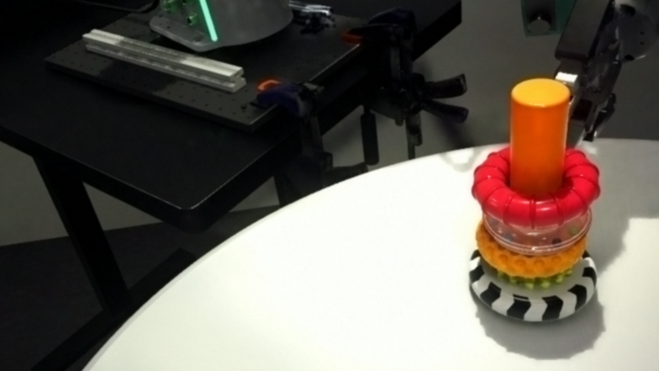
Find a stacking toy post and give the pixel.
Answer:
(540, 119)

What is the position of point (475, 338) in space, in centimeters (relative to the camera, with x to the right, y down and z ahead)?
(12.0, 12.6, 58.3)

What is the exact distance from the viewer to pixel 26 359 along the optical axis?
6.911 feet

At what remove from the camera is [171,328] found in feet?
2.087

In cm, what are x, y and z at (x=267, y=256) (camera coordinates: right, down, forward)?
(-6.1, 7.0, 69.8)

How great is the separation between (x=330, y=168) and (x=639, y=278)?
0.386m

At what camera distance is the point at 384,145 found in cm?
242.9

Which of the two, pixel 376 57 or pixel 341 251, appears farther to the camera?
pixel 376 57

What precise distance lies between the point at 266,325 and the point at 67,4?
3.210 ft

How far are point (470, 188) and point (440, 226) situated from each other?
67 millimetres

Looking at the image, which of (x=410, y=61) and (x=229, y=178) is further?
(x=410, y=61)

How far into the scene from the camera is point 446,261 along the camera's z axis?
66.0 cm

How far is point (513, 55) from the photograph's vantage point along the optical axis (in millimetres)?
2261

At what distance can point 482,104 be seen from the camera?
236.0 cm

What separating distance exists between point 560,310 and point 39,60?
36.75 inches

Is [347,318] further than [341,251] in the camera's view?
No

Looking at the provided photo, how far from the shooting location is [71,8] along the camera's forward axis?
133.1cm

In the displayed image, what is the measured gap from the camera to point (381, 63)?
98.2cm
